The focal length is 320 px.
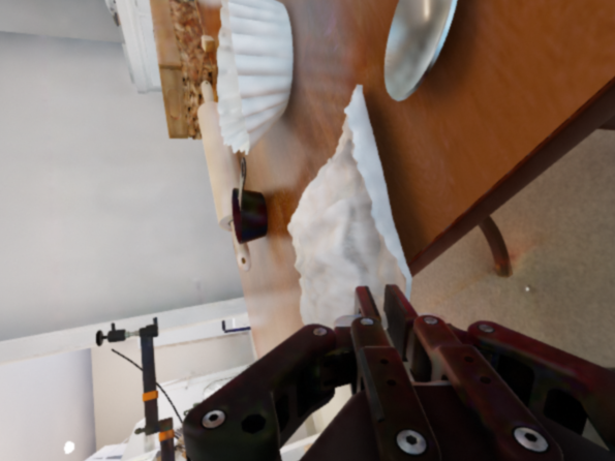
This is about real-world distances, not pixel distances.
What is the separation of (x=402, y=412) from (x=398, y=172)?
13.3cm

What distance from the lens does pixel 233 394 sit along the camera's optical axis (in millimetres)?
85

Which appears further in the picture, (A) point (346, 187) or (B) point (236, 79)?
(B) point (236, 79)

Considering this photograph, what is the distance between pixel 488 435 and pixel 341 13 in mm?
239

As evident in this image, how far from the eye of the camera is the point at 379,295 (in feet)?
0.574

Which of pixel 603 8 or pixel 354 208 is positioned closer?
pixel 603 8

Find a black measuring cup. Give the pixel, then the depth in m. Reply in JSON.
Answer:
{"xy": [253, 205], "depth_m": 0.456}

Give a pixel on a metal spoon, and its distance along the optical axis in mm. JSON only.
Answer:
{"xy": [408, 63], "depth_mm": 147}

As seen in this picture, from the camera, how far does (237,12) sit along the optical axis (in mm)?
284

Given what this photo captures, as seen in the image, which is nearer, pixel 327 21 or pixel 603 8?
pixel 603 8

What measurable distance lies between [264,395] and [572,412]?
3.92 inches

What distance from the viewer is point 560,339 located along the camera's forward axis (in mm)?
814

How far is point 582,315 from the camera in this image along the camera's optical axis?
0.763 meters

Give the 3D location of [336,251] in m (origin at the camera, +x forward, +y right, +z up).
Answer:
(0.176, 0.016, -0.012)

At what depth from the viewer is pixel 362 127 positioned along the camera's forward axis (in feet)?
0.582

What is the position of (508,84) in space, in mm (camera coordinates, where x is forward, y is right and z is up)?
(115, 71, 51)

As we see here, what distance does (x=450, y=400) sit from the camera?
83 mm

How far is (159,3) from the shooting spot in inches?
33.48

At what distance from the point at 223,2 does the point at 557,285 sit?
3.121ft
